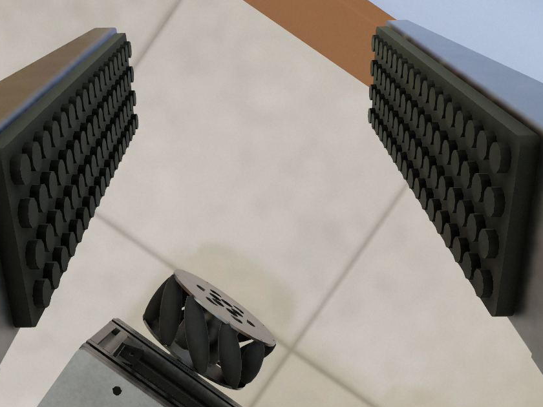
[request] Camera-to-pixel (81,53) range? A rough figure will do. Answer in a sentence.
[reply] The estimated depth of pixel (81,53) from the camera is 4 in.
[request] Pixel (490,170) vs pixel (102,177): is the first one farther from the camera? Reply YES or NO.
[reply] NO.
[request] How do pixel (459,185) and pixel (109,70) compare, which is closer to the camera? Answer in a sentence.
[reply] Out of pixel (459,185) and pixel (109,70), closest to the camera is pixel (459,185).
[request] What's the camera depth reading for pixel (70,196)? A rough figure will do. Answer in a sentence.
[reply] Pixel (70,196) appears at a camera distance of 3 in.
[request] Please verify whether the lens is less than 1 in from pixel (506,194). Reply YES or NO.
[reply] NO.
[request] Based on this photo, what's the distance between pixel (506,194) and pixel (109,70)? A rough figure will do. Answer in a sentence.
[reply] Measured in 3D, the distance from pixel (506,194) to pixel (109,70) is 3 in.
